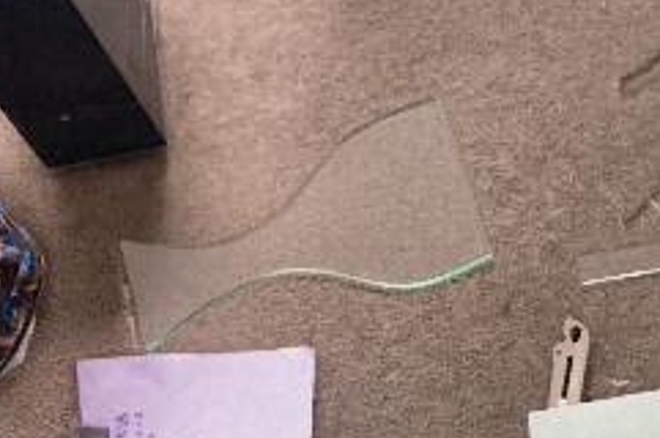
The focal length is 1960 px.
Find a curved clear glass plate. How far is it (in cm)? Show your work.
Position in the image: (373, 220)
Edge pixels: (131, 291), (468, 179)
Apparent size = sqrt((468 - 131)^2 + (291 - 179)^2) = 355 px
Physical size ≈ 37.0 cm
Depth = focal length * physical size / apparent size = 1960 * 37.0 / 355 = 204.3 cm
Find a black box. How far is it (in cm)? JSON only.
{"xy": [86, 50], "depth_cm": 198.9}
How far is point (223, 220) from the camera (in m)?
2.079
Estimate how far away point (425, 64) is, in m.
2.079
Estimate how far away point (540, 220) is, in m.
1.948
